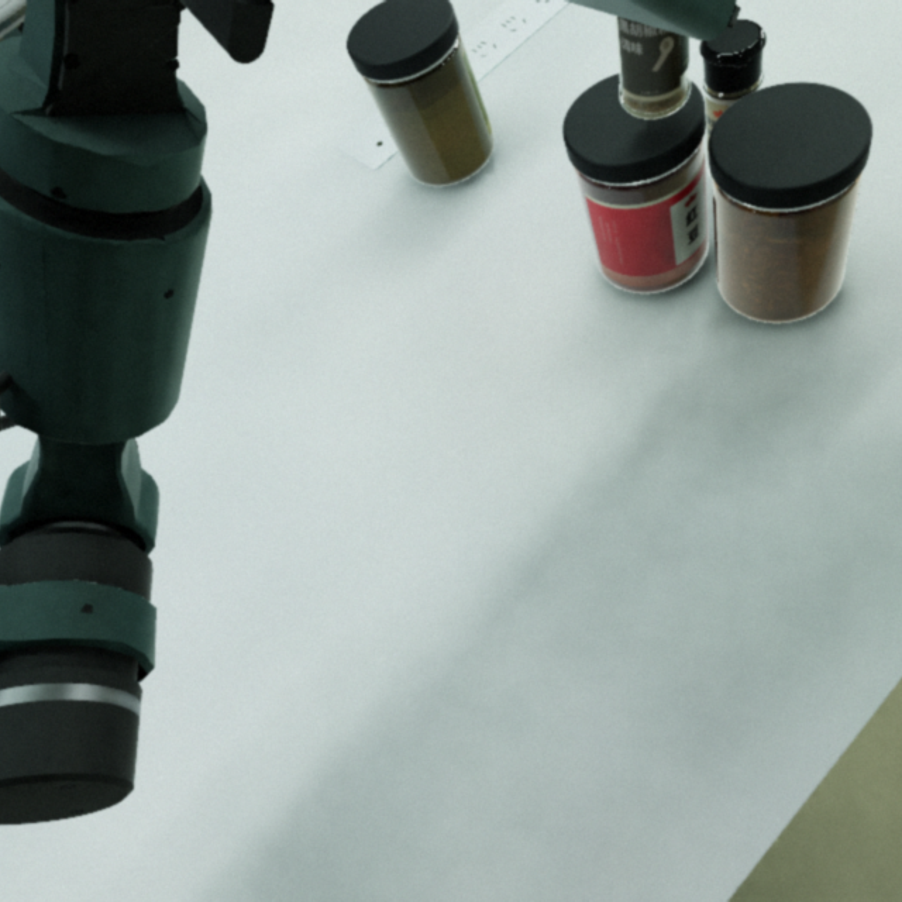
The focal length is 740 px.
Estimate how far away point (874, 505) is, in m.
0.42
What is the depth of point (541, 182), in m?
0.61
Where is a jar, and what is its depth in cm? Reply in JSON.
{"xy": [651, 221], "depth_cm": 46.4}
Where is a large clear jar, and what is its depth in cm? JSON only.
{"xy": [419, 107], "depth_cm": 56.6}
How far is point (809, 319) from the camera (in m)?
0.49
